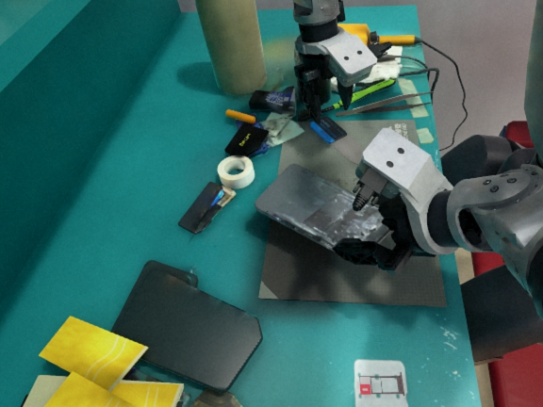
[request] From this vantage point, how far off is the yellow slab at (101,356) (meters)? Format: JSON
[reply] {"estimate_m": 0.38}
[request] The phone at (218,342) — depth (meters)? Format: JSON
[reply] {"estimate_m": 0.40}
[request] From the camera's viewpoint, is the black card at (251,135) closer in than pixel (181,370)? Format: JSON
[reply] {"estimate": false}
[request] Tell me how far it is between the black card at (251,135) and pixel (310,288). Give it in meters. Format: JSON
[reply] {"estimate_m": 0.28}
[request] Tell me how far into the scene the beige bottle at (226,52) sits, measured from the camera. Give it in meters. Format: JSON
[reply] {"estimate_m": 0.62}
[request] Looking at this photo, would you say pixel (239,29) is nearer to the camera than pixel (486,190)? Format: JSON
[reply] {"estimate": false}
[request] Camera distance of pixel (310,288) (meters)? Format: JSON
[reply] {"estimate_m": 0.43}
[request] Depth to pixel (67,405), please. Give it in meters. Format: JSON
[reply] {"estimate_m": 0.36}
